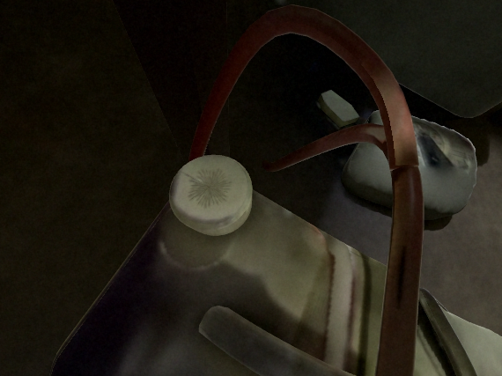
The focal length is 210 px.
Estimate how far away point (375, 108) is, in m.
0.542
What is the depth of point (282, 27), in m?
0.132
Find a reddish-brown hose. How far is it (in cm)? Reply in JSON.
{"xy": [315, 26], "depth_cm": 12.6}
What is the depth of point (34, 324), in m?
0.280
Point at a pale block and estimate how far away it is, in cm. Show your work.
Position in the image: (331, 99)
Endpoints: (322, 93), (352, 123)
Size in the image = √((352 - 322)² + (123 - 93)²) = 42 px
Physical size ≈ 9.8 cm
Depth = focal length × physical size / size in the image = 210 × 9.8 / 42 = 49.0 cm
